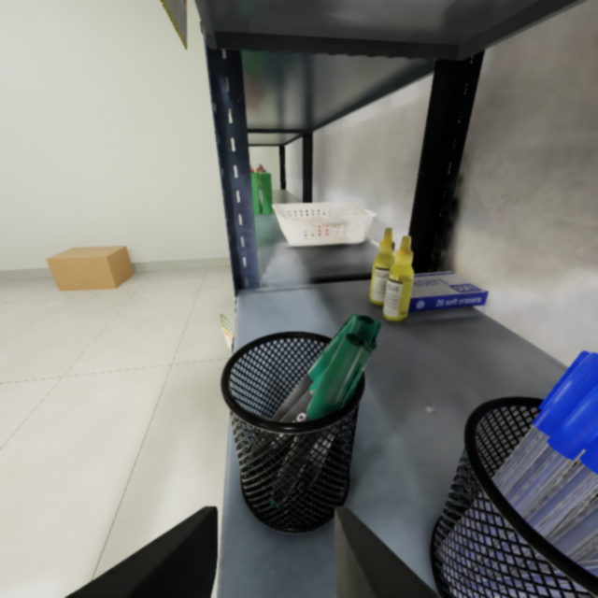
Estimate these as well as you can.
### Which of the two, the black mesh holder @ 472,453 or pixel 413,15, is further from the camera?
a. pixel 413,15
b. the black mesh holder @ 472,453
a.

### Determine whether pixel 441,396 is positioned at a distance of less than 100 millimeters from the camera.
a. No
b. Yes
a.

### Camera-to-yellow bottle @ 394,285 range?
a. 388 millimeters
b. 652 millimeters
a.

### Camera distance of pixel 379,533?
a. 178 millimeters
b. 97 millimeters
a.

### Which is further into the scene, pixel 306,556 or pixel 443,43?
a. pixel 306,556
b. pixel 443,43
b.

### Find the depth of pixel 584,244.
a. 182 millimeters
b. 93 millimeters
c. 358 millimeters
c.

